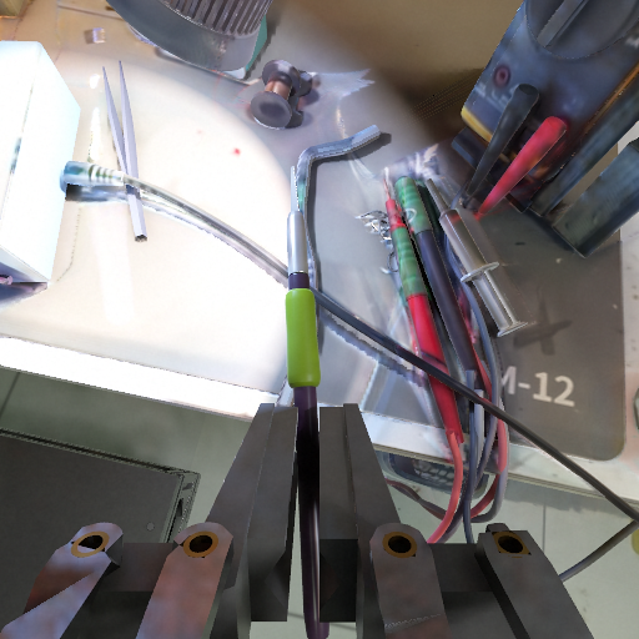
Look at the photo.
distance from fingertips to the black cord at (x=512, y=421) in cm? About 12.1cm straight-line.
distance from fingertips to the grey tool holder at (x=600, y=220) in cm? About 19.9cm straight-line.
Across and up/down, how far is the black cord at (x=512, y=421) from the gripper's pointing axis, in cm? It's 9.7cm to the right and 3.0cm down in the gripper's frame.
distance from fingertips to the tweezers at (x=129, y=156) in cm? About 19.7cm straight-line.
